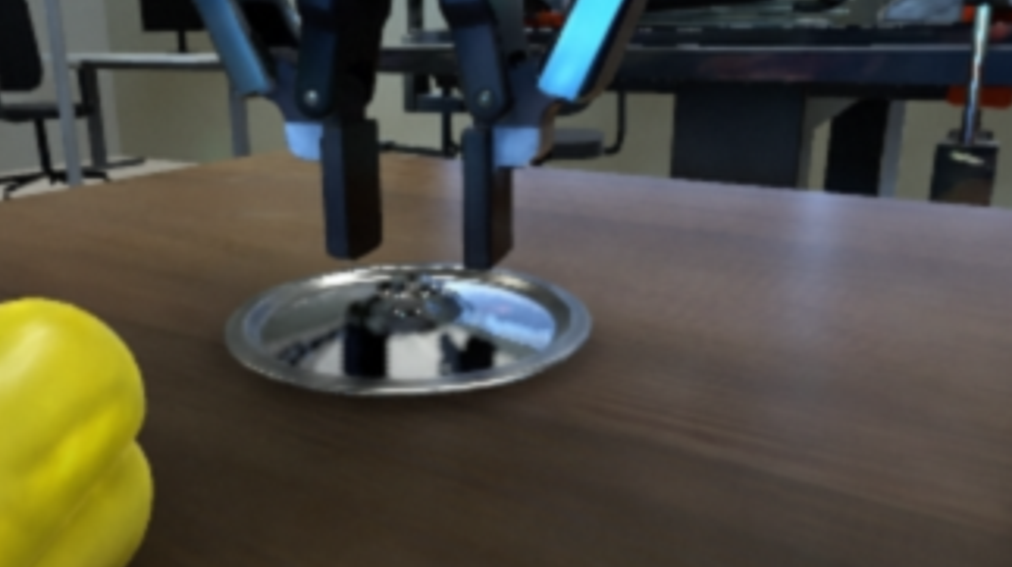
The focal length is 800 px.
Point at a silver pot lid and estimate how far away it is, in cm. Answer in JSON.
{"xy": [490, 317], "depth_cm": 21.8}
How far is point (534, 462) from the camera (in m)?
0.153
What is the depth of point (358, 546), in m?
0.128
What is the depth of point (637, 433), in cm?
16.3
